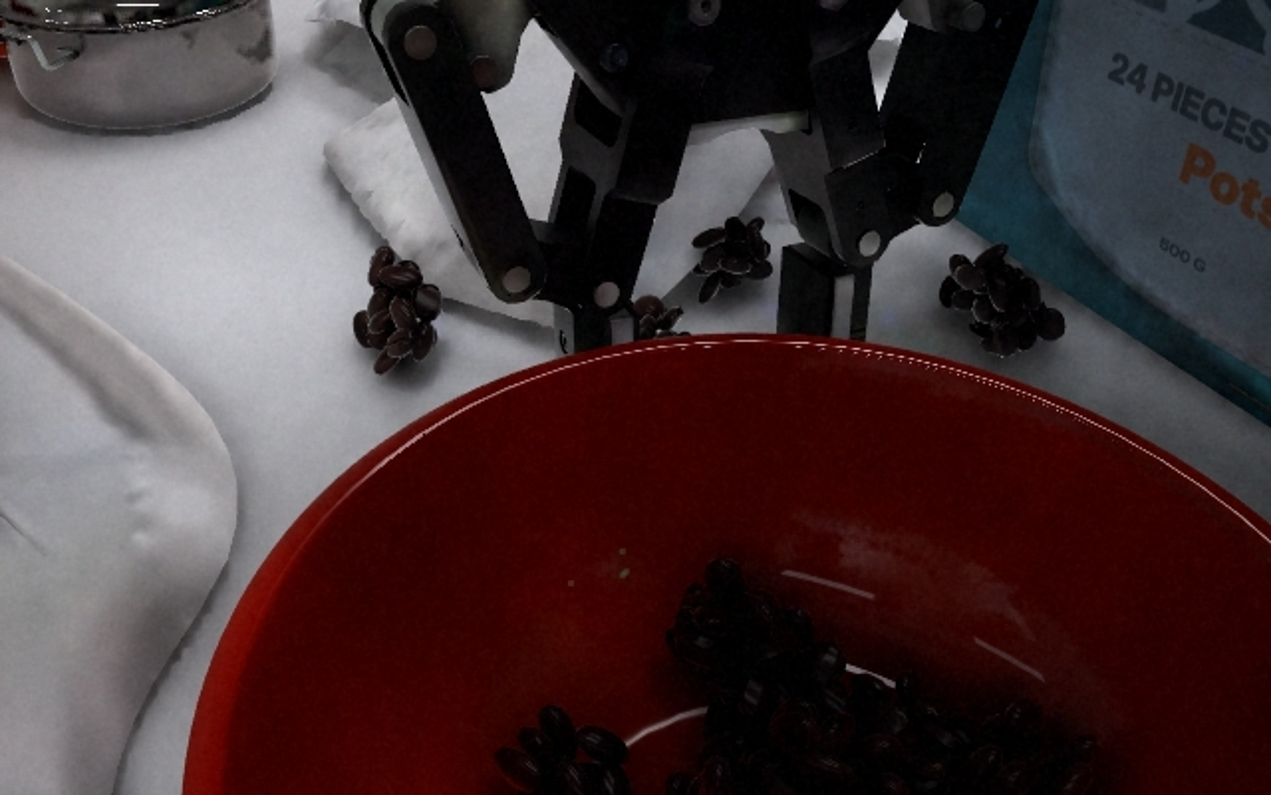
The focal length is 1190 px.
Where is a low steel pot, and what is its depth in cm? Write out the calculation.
Position in the image: (241, 42)
Opposite edges: (14, 78), (277, 58)
Size in pixels = sqrt((277 - 14)^2 + (78 - 58)^2) = 264 px
True size: about 8.6 cm
Depth = focal length * true size / size in pixels = 1190 * 8.6 / 264 = 38.8 cm
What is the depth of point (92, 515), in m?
0.24
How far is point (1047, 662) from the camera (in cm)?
21.1
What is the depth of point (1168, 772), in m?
0.19
